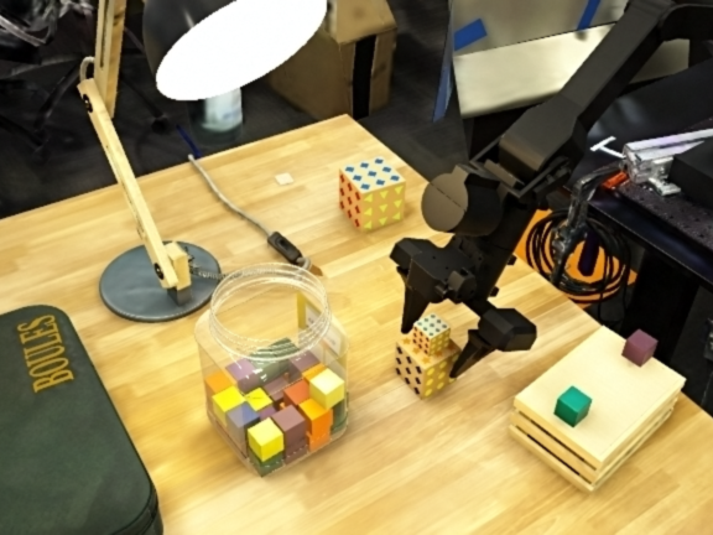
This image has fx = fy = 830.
<question>Could you work out the distance between the clear plastic jar near column 303, row 334 and the wooden crate near column 622, row 427? I need it in cm. No need to be exact. Spell it out.</question>
<answer>Thirty-four centimetres.</answer>
<question>Distance of the large patterned cube near column 373, row 190 from the lens? I need it in cm. No need to be exact. Spell it out.</question>
<answer>One hundred eleven centimetres.</answer>
<question>Give me the depth of the wooden crate near column 622, row 427. I need it in cm. No need to be exact. Spell it out.</question>
<answer>Eighty-two centimetres.</answer>
<question>What's the distance from my viewpoint to the spot at column 369, row 379? I need it in cm. No need to be exact. Spell it out.</question>
<answer>Ninety-five centimetres.</answer>
<question>Give me the depth of the clear plastic jar near column 303, row 334. I need it in cm. No need to be exact. Spell it out.</question>
<answer>Seventy-five centimetres.</answer>
<question>If you measured straight from the black power cord switch near column 277, row 240 to the spot at column 151, row 424 with a ruler, what would you get? I need it in cm. No need to be exact. Spell it out.</question>
<answer>Thirty-one centimetres.</answer>
<question>Is the spot at column 240, row 510 farther from the camera than the spot at column 154, row 294, or is it the other way around?</question>
<answer>The spot at column 154, row 294.</answer>
